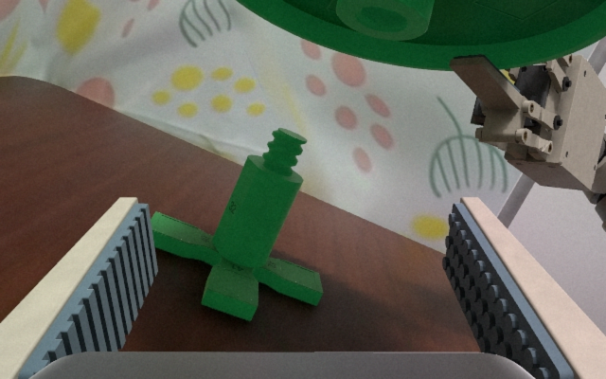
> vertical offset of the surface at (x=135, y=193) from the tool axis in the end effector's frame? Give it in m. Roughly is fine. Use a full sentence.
The TCP, moving up or down in the gripper's own frame to center on the surface at (x=135, y=193), needs to go 0.11 metres down.
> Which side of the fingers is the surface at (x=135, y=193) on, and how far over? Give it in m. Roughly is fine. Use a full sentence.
For the fingers to line up with the surface at (x=135, y=193), the hand should shift 0.14 metres left.
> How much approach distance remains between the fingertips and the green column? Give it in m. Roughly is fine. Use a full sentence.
Ignoring sideways offset, the green column is ahead of the fingertips along the tool axis by 0.18 metres.
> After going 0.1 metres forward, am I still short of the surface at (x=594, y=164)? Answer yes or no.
yes
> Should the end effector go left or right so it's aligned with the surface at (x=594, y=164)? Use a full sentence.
Aligning the TCP with the surface at (x=594, y=164) requires a shift to the right.
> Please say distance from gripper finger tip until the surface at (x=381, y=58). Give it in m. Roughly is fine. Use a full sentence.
The gap from the gripper tips to the surface at (x=381, y=58) is around 0.23 metres.
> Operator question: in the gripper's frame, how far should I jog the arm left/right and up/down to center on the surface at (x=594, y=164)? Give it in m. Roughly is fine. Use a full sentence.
To center the surface at (x=594, y=164) on the tool axis, the gripper moves 0.23 metres right and 0.09 metres down.
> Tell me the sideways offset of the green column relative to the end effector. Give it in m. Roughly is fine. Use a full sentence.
The lateral shift required before the jaws line up with the green column is 0.03 metres left.
